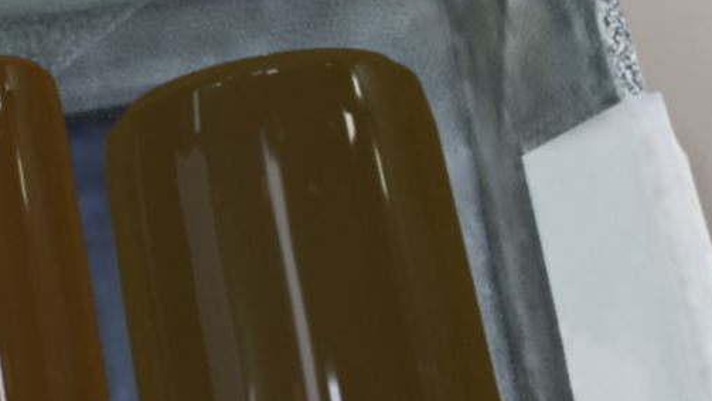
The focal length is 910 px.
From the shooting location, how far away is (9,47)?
270 mm

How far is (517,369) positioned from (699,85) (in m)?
0.11

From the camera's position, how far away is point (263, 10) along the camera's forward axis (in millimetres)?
288

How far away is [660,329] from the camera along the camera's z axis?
21.6 cm

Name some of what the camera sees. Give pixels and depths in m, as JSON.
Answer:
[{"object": "white paper", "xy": [650, 272], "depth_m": 0.216}, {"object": "brown glass bottle", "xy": [262, 330], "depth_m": 0.118}]

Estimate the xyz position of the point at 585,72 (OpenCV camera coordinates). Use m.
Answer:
(0.055, -0.031, 0.233)

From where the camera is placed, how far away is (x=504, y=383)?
0.28m

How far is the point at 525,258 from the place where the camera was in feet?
0.88

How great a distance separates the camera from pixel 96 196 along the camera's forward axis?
27.8cm

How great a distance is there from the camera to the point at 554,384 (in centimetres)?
26.2

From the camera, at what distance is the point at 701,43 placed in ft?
1.05

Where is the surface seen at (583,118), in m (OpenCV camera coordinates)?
(0.055, -0.020, 0.233)
